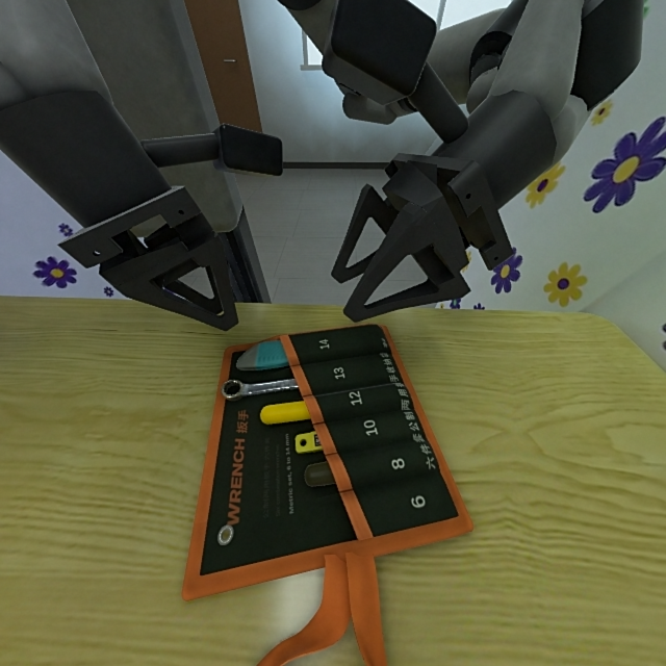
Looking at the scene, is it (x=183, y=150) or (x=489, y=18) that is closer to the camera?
(x=183, y=150)

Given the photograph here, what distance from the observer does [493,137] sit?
0.118 meters

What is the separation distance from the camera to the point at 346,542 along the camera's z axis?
157mm

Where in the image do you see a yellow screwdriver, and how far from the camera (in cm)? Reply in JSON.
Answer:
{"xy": [271, 411], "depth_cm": 20.4}

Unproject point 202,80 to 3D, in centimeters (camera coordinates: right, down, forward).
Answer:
(-14.5, -28.1, 24.7)

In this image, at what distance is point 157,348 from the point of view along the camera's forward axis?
0.905ft

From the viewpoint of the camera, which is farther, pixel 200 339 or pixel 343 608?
pixel 200 339

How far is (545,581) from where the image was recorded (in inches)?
5.89

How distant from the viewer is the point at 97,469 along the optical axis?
0.192m

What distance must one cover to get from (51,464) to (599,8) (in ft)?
1.553

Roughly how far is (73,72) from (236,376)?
0.223 m

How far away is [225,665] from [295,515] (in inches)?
2.95

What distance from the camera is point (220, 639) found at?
13.5cm

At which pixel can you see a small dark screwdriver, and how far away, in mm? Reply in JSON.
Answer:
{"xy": [321, 469], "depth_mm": 175}

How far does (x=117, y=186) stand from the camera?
119 mm

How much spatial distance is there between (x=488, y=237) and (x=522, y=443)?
0.194 meters

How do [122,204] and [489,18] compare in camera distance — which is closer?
[122,204]

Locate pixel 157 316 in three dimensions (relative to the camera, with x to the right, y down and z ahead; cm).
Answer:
(-24.5, -2.3, 31.1)

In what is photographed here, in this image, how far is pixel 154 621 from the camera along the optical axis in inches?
5.48

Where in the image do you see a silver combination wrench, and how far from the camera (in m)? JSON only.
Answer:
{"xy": [264, 388], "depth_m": 0.233}
